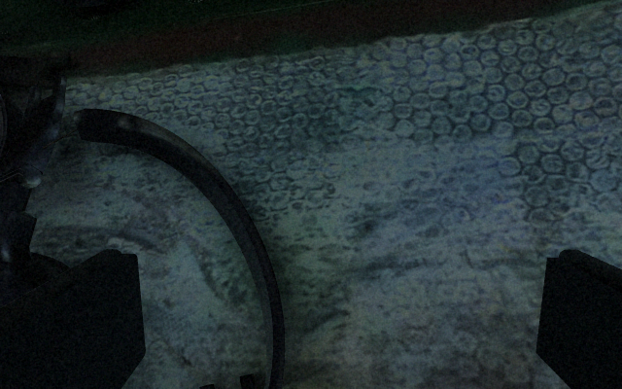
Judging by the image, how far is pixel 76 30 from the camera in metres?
0.294

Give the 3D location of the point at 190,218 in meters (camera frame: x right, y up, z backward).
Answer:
(-0.067, -0.013, -0.216)

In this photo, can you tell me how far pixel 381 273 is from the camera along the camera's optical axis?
0.185 metres

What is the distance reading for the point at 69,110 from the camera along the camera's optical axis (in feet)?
0.867

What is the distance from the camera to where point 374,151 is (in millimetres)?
208

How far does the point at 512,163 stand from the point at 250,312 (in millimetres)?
149

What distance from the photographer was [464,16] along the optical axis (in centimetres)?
22.7

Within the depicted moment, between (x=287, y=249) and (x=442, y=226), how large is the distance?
7.8 cm

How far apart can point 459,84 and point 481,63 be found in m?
0.018

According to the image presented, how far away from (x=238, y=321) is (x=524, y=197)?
15.0cm

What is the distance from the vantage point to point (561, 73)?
0.202 meters

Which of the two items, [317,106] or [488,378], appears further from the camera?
[317,106]

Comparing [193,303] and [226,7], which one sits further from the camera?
[226,7]

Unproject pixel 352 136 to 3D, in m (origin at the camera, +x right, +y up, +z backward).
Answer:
(0.023, 0.032, -0.214)

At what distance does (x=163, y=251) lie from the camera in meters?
0.212

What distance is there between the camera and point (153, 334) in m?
0.197

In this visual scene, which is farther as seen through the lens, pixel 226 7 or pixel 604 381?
pixel 226 7
